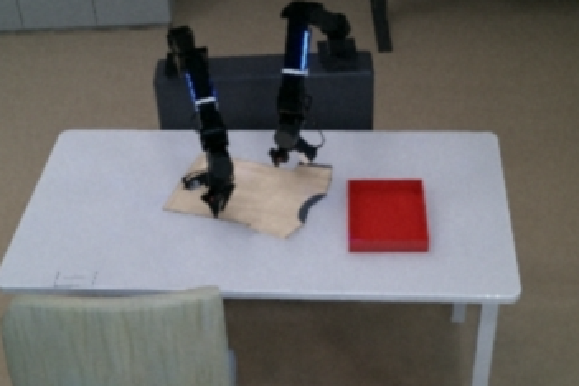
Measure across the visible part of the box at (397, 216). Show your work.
True size ~ 22.2 cm
Edge pixels: (348, 216), (427, 216)
Size in the image = 427 - 348 = 79 px
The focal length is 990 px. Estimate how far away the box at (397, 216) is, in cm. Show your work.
Distance from the camera = focal length * true size / size in the image = 990 * 22.2 / 79 = 278.2 cm
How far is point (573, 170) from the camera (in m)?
4.20
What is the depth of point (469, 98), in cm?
467.6
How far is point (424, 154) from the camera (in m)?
3.03
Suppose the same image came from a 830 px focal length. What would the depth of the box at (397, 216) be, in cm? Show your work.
Distance from the camera = focal length * true size / size in the image = 830 * 22.2 / 79 = 233.2 cm
